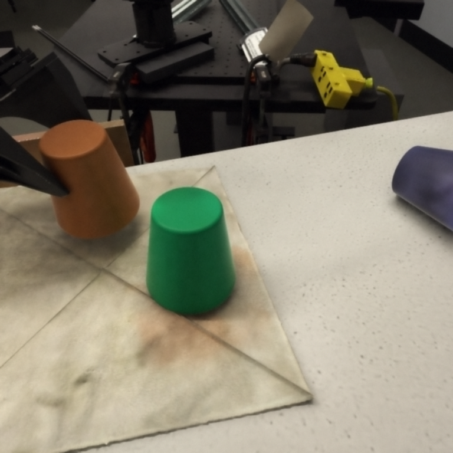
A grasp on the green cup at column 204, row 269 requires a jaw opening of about 64 mm.
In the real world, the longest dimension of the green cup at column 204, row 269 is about 101 mm.
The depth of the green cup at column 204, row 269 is 283 mm.
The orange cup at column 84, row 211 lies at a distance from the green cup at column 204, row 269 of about 117 mm.
